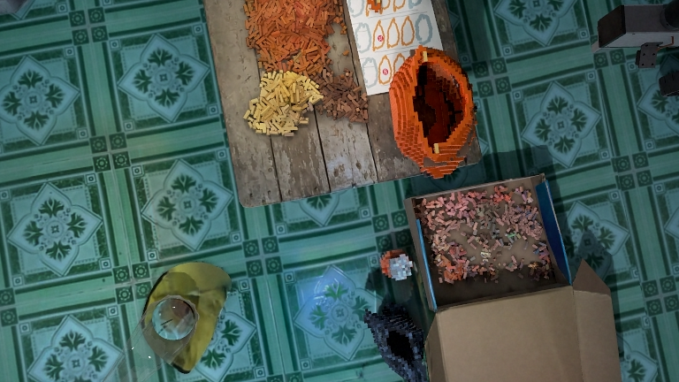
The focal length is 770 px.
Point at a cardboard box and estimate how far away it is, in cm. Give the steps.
Location: (491, 325)
Opposite edges: (427, 299), (597, 275)
Apparent size = √((597 - 427)² + (299 - 275)²) = 172 px
True size ≈ 40.0 cm
Depth = focal length × true size / apparent size = 770 × 40.0 / 172 = 179.1 cm
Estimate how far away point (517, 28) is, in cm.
193.4
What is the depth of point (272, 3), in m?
1.564
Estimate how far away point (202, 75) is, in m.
1.868
